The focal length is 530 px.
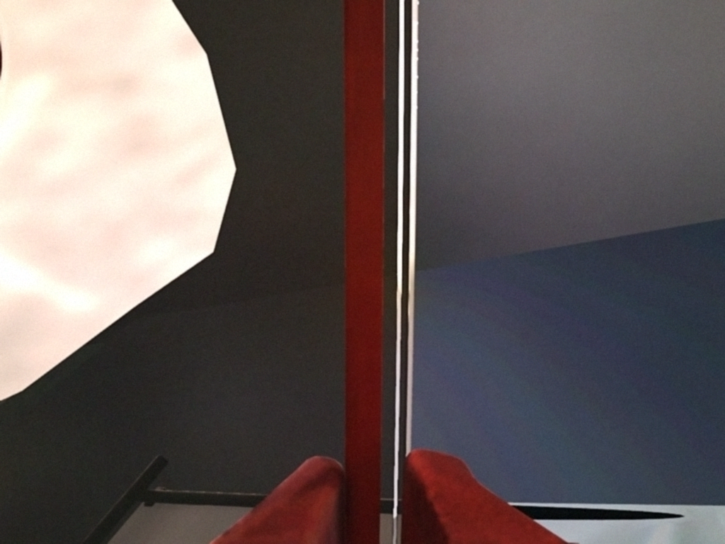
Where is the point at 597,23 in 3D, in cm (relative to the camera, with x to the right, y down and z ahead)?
(68.4, -72.1, 154.7)

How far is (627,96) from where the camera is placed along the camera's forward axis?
1.614m

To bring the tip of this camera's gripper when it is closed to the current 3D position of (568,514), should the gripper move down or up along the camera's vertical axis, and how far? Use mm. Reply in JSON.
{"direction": "down", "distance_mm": 199}

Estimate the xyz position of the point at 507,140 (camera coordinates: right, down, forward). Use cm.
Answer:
(48.8, -44.3, 179.7)

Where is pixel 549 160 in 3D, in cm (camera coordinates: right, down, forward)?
(62.5, -37.3, 178.4)

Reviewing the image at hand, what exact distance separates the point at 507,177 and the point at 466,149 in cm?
17.1

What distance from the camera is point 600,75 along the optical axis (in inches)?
63.41

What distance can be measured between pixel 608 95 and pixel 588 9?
256 mm

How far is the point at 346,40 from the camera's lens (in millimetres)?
70

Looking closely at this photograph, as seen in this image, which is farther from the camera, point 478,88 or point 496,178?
point 496,178

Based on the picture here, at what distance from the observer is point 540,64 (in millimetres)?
1649

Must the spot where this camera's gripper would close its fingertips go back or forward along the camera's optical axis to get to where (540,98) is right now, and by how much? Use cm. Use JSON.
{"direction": "forward", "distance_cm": 160.9}

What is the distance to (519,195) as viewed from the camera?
1878 mm

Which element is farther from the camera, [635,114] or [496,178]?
[496,178]

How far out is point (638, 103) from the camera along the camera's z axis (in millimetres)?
1613

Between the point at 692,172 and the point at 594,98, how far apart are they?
0.384 metres

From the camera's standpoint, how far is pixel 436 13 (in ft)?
5.496

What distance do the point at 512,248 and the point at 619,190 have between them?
0.414 metres

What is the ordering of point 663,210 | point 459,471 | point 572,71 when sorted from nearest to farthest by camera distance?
1. point 459,471
2. point 572,71
3. point 663,210

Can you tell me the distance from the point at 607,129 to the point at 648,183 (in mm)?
226

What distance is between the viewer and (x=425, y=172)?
1.951 meters

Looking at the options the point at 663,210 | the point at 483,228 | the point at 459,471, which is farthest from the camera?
the point at 483,228

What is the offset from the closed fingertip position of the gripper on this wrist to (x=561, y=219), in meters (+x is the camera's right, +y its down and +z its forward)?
(0.696, -0.222, 1.783)

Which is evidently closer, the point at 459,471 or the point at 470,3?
the point at 459,471

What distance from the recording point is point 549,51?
162.4cm

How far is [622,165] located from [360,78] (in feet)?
6.145

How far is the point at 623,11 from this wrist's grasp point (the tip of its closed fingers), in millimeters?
1783
